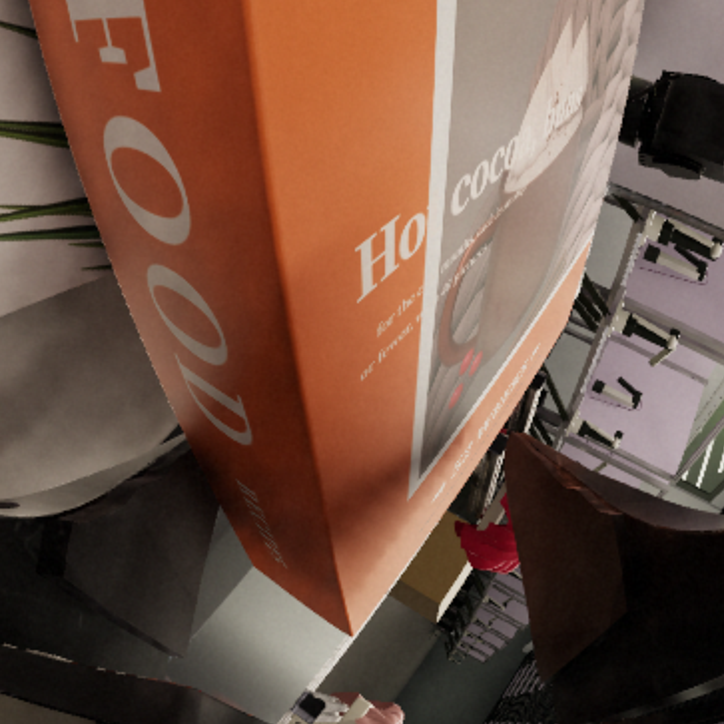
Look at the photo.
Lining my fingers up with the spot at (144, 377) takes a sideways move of 6 centimetres to the left.
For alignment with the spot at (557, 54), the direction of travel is right.
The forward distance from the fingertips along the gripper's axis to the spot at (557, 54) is 2 centimetres.
